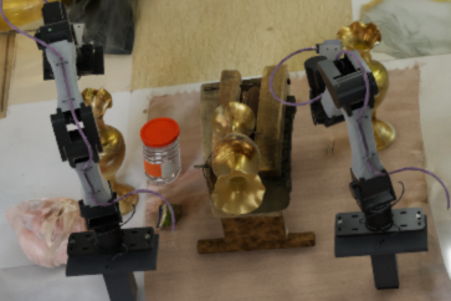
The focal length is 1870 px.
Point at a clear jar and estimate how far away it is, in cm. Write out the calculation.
Pixel: (158, 164)
Opposite edges: (144, 163), (179, 160)
Apparent size = sqrt((179 - 144)^2 + (163 - 160)^2) = 35 px
Actual size ≈ 8.9 cm
Distance = focal length * actual size / apparent size = 1870 * 8.9 / 35 = 475.5 cm
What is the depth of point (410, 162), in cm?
461.7
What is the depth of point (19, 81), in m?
5.084
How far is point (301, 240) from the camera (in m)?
4.433
